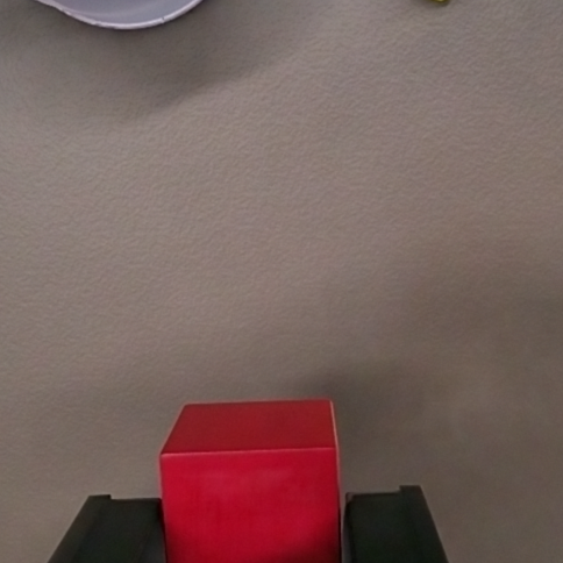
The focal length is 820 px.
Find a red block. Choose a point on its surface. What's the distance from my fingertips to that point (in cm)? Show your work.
Where the fingertips would meet: pixel (256, 531), depth ≈ 17.3 cm
Red block: pixel (237, 517), depth ≈ 16.0 cm
Forward = object depth − fingertip depth = 16.0 − 17.3 = -1.3 cm
Right of the fingertips ≈ -0.3 cm
Down from the fingertips ≈ -0.6 cm
Distance = √(forward² + right² + down²) = √((-1.3)² + (-0.3)² + (-0.6)²) = 1.5 cm
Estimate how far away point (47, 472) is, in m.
0.30
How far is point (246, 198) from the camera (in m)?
0.28
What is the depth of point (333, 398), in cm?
29.1
